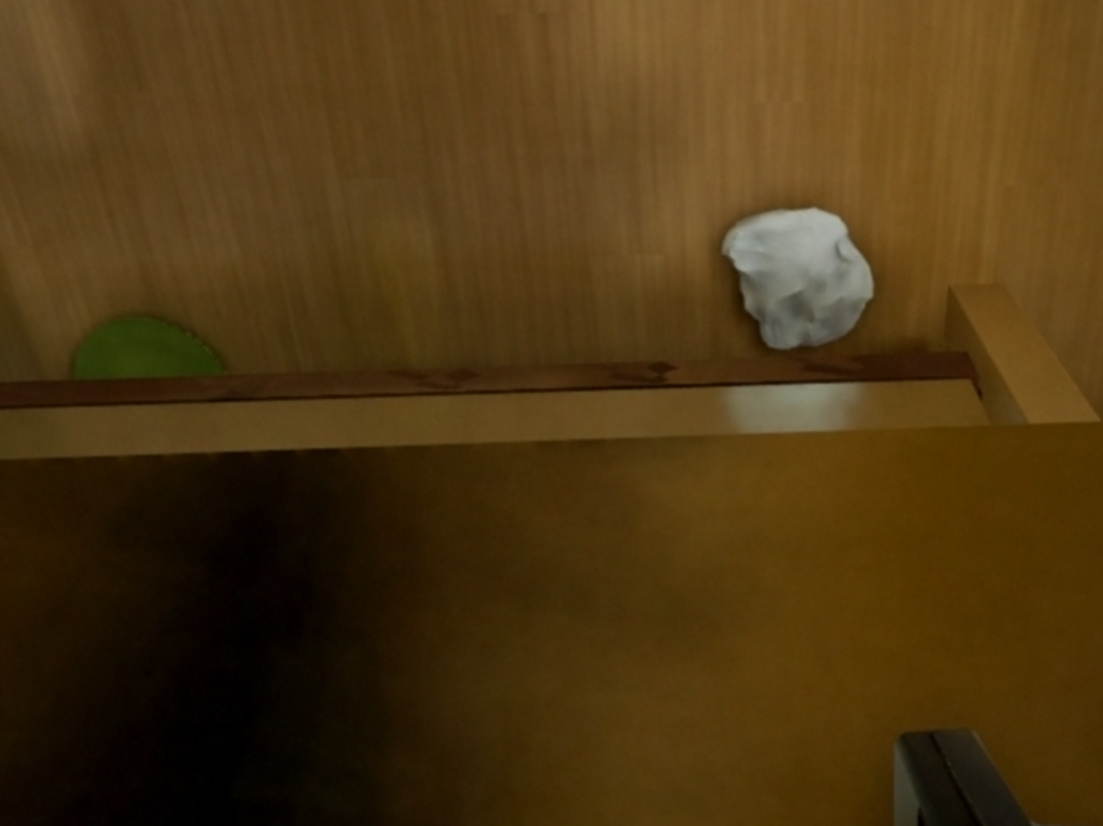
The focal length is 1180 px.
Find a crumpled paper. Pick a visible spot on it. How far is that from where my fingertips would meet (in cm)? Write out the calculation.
Where the fingertips would meet: at (930, 795), depth ≈ 16.7 cm
Crumpled paper: at (799, 255), depth ≈ 89.3 cm
Ahead = object depth − fingertip depth = 89.3 − 16.7 = 72.6 cm
Right of the fingertips ≈ 7.2 cm
Down from the fingertips ≈ -26.5 cm
Total distance = √(ahead² + right² + down²) = √(72.6² + 7.2² + (-26.5)²) = 77.6 cm
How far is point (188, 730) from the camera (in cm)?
20.2
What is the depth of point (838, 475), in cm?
26.5
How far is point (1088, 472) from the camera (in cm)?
26.1
